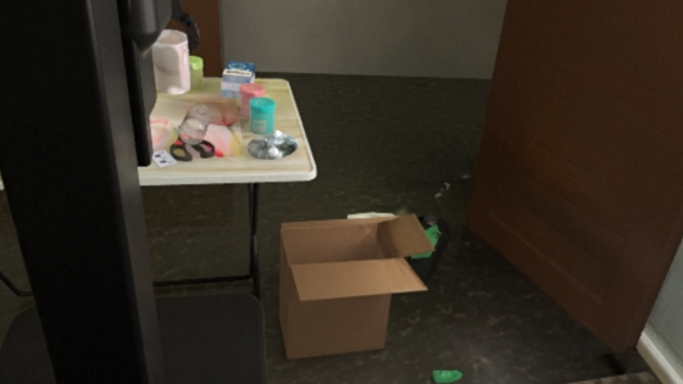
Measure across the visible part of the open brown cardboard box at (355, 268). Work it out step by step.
True size ≈ 41.7 cm
Opposite edges: (352, 218), (361, 350)
Apparent size = √((361 - 352)² + (350 - 218)²) = 132 px
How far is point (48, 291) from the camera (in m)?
0.96
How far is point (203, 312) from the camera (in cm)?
155.3
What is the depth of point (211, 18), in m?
3.29
